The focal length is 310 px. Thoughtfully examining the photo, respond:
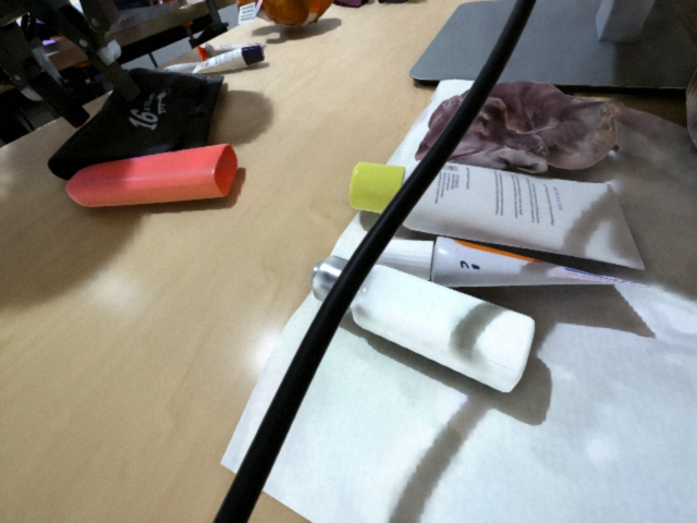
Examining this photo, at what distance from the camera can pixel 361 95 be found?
275 mm

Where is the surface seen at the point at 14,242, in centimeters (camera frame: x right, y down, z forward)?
(-21.1, -1.2, 19.6)

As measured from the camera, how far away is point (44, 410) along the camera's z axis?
12.2 cm

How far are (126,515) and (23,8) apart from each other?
310 millimetres

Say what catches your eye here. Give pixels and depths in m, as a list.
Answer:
- white squeeze tube (468, 214): 0.133 m
- little toothpaste tube (455, 266): 0.117 m

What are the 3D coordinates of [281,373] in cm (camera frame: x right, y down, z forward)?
(-2.5, 4.2, 11.7)

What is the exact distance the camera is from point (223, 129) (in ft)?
0.869

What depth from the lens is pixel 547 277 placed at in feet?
0.358

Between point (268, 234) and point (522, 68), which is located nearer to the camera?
point (268, 234)

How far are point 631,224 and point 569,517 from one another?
0.414 ft

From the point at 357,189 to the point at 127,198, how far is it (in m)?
0.151

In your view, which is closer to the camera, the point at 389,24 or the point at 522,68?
the point at 522,68

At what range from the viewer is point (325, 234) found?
16.6 cm

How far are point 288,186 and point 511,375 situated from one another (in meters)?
0.160

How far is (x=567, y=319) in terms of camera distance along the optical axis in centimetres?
11.7

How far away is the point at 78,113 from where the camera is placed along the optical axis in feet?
0.898

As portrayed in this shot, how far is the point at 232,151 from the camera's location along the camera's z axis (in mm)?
213

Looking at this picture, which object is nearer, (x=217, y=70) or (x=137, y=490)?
(x=137, y=490)
